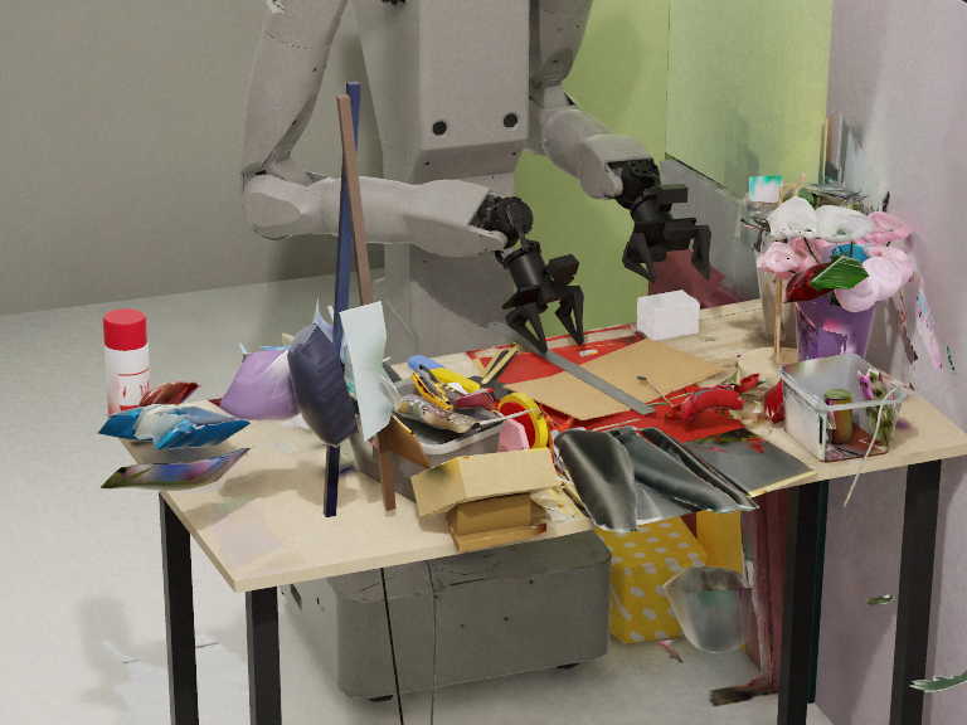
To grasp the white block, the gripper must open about 0.10 m.
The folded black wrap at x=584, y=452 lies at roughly 3.88 m from the camera.
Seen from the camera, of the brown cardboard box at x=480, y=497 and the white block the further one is the white block.
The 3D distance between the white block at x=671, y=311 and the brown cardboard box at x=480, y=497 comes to 0.77 m.
